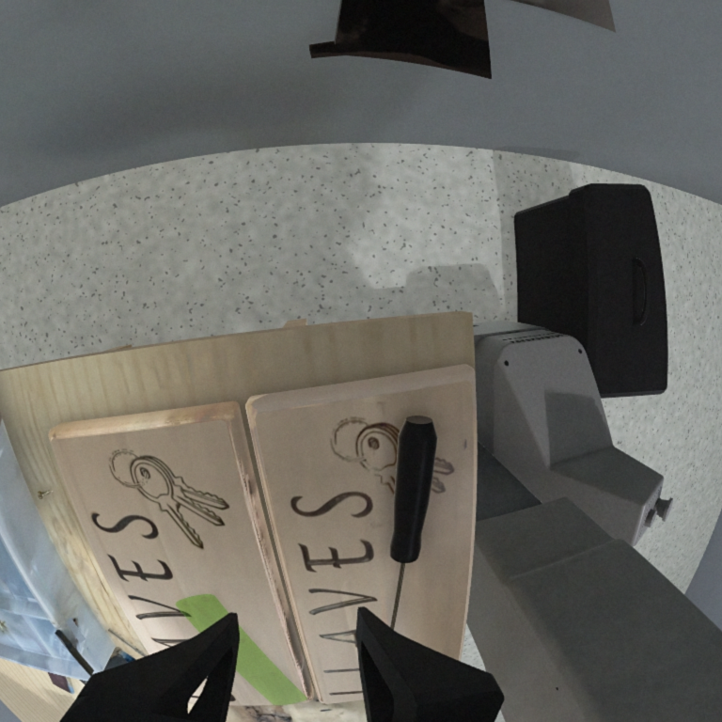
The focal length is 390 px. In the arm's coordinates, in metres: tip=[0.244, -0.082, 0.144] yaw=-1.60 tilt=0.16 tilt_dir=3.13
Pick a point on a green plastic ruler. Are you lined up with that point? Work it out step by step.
Green plastic ruler: pixel (269, 675)
Spot straight below the gripper: (301, 509)
Gap right in the image ≈ -0.028 m
Gap up in the image ≈ -0.173 m
Image right, in the arm's axes = (cos(yaw), sin(yaw)) = (cos(-1.60), sin(-1.60)) = (-0.029, -1.000)
Image up, in the arm's axes = (-sin(yaw), cos(yaw)) = (1.000, -0.029)
Move = gap right × image right + gap up × image up = -0.028 × (-0.029, -1.000) + (-0.173) × (1.000, -0.029) = (-0.172, 0.033) m
Goal = tip + move = (0.244, -0.082) + (-0.172, 0.033) = (0.072, -0.049) m
Distance to move = √((-0.172)² + 0.033²) = 0.175 m
Lined up (within 0.02 m)? 0.175 ≥ 0.02, so no
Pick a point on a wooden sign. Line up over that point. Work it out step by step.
Wooden sign: pixel (160, 550)
Spot straight below the gripper: (301, 509)
Gap right in the image ≈ -0.092 m
Gap up in the image ≈ -0.039 m
Image right, in the arm's axes = (cos(yaw), sin(yaw)) = (cos(-1.60), sin(-1.60)) = (-0.029, -1.000)
Image up, in the arm's axes = (-sin(yaw), cos(yaw)) = (1.000, -0.029)
Move = gap right × image right + gap up × image up = -0.092 × (-0.029, -1.000) + (-0.039) × (1.000, -0.029) = (-0.036, 0.093) m
Goal = tip + move = (0.244, -0.082) + (-0.036, 0.093) = (0.208, 0.011) m
Distance to move = √((-0.036)² + 0.093²) = 0.100 m
Lined up before the move (within 0.02 m)? 0.100 ≥ 0.02, so no
